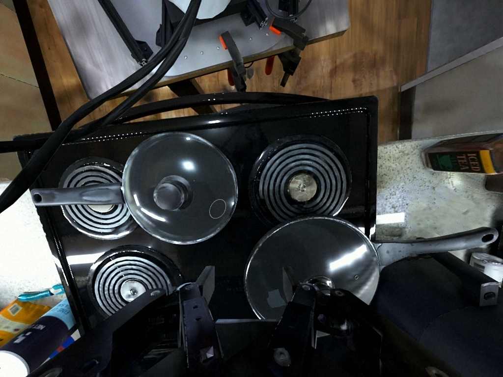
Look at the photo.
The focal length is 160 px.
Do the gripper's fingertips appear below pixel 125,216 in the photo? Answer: yes
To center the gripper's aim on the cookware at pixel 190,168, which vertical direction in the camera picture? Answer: up
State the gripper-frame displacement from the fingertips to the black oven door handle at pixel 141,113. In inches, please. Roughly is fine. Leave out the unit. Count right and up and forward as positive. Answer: -10, 11, 8
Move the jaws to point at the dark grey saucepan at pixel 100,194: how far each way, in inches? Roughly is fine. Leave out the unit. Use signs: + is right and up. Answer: -10, 3
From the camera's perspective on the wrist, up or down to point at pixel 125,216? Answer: up
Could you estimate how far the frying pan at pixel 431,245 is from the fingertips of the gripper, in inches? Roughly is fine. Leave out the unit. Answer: 14
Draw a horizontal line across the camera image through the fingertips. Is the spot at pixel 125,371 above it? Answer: no
